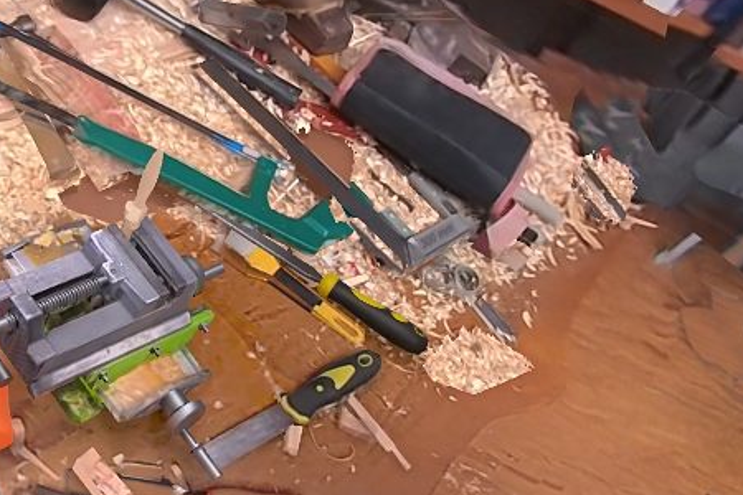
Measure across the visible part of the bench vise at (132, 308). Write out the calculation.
Real size ≈ 16.2 cm
Endpoints: (80, 424), (165, 237)
Size in pixels = √((165 - 80)² + (424 - 237)²) = 205 px
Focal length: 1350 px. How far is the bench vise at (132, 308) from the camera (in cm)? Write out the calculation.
Distance = focal length · real size / size in pixels = 1350 · 16.2 / 205 = 106.7 cm
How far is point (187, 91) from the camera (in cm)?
132.1
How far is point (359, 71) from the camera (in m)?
1.345
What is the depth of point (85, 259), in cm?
104.1
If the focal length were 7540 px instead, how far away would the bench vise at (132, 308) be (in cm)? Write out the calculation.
Distance = focal length · real size / size in pixels = 7540 · 16.2 / 205 = 595.8 cm
